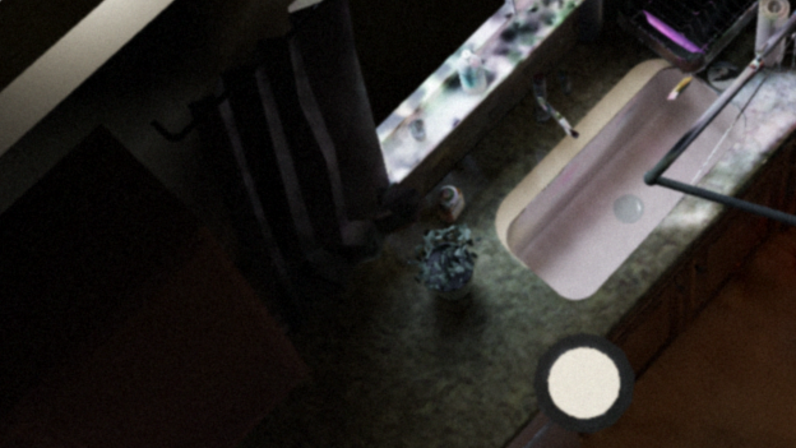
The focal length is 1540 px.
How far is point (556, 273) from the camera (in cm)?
428.7
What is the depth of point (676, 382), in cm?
480.7
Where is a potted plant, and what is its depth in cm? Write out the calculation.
Position in the image: (445, 273)
Endpoints: (436, 292), (448, 228)
Apparent size = √((448 - 436)² + (292 - 228)²) = 65 px
True size ≈ 16.6 cm
Depth = focal length × true size / apparent size = 1540 × 16.6 / 65 = 393.3 cm
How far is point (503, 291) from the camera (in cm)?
405.6
